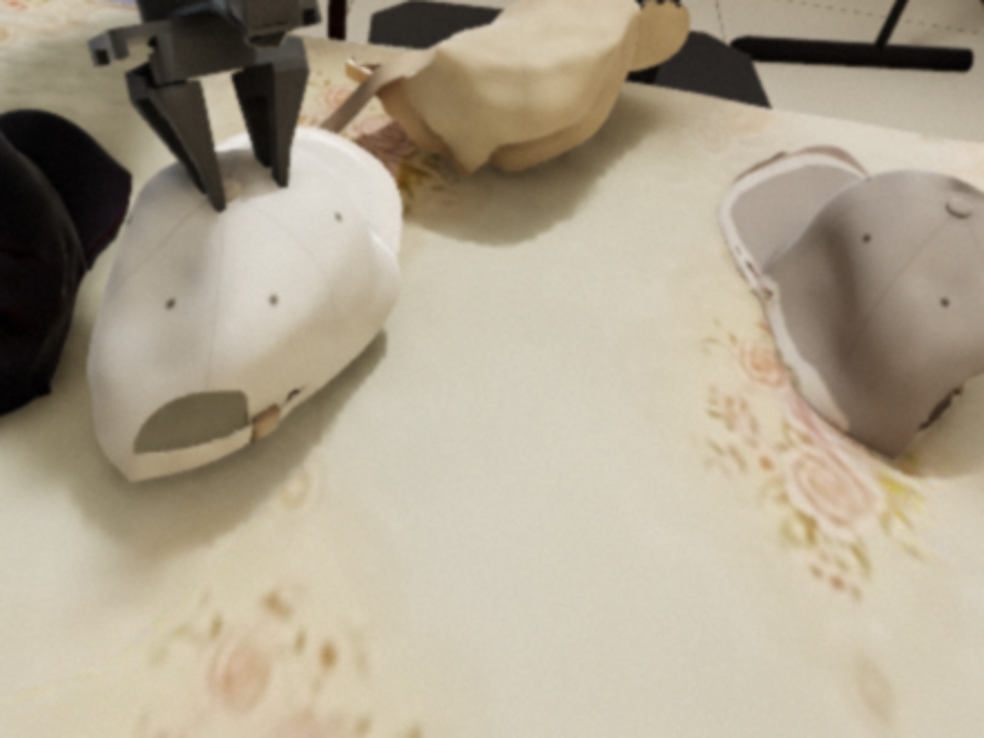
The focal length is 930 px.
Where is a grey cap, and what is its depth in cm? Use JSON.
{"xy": [956, 282], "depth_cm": 55.3}
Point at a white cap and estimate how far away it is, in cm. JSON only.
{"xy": [282, 275], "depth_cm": 45.4}
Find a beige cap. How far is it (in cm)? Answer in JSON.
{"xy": [543, 61], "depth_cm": 62.5}
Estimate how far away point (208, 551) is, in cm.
47.6
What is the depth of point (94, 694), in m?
0.420
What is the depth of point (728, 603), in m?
0.493
